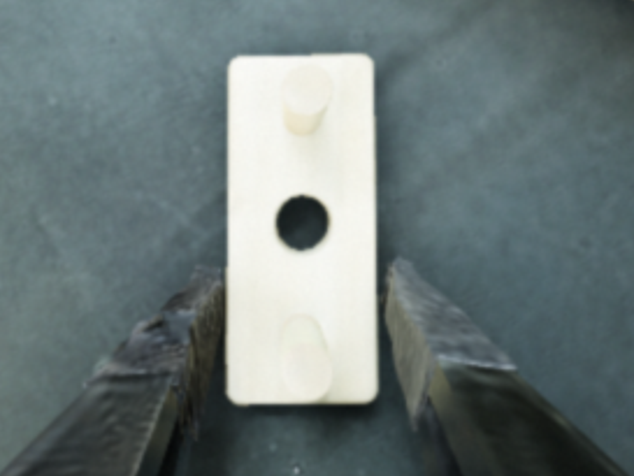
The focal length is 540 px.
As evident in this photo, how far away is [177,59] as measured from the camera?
0.115 metres

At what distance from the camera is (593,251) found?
0.409ft

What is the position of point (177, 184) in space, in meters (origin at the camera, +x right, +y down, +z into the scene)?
(-0.031, -0.013, 0.118)

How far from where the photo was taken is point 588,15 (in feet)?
0.395

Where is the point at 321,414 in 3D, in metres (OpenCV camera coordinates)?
(0.000, 0.036, 0.124)

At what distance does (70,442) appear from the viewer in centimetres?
7.4

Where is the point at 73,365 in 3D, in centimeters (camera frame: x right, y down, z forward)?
(-5.3, 2.6, 11.9)

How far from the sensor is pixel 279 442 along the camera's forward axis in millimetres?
123

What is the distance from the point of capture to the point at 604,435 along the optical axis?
0.419 ft

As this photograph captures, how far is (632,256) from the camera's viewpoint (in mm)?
125

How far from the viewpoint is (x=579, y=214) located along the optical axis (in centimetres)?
12.4

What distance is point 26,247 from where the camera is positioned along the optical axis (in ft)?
0.382
